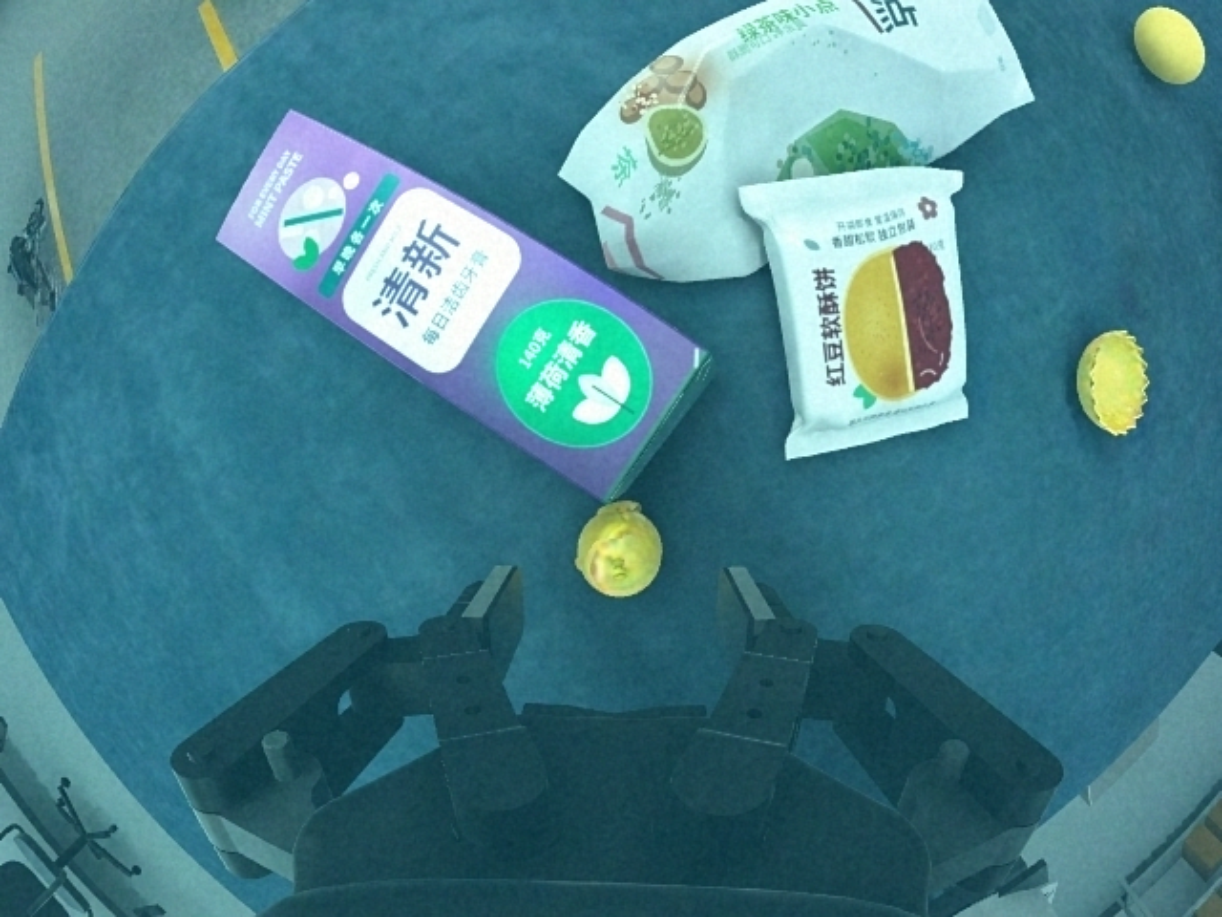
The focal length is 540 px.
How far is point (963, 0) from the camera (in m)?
0.116
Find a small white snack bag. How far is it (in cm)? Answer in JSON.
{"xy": [892, 327], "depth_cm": 15.9}
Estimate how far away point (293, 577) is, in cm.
21.1
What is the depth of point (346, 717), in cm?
10.0
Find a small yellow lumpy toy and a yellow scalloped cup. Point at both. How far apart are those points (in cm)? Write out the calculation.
Small yellow lumpy toy: at (623, 556), depth ≈ 17.3 cm
Yellow scalloped cup: at (1104, 363), depth ≈ 17.9 cm
Gap across the image ≈ 24.8 cm
Depth gap = 17.9 - 17.3 = 0.6 cm
Distance = √(gap across the image² + depth gap²) = √(24.8² + 0.6²) = 24.8 cm
